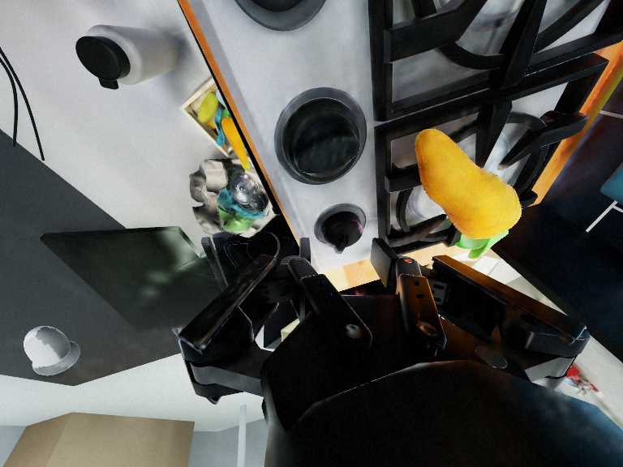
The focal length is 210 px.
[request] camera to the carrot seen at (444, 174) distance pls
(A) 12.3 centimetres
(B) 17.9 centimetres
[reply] A
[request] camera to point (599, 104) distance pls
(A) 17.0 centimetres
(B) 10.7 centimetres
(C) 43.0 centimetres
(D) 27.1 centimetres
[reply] A
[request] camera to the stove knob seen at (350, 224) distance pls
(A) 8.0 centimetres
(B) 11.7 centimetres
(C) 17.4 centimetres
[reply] C
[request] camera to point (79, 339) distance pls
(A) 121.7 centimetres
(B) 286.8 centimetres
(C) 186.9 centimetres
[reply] A
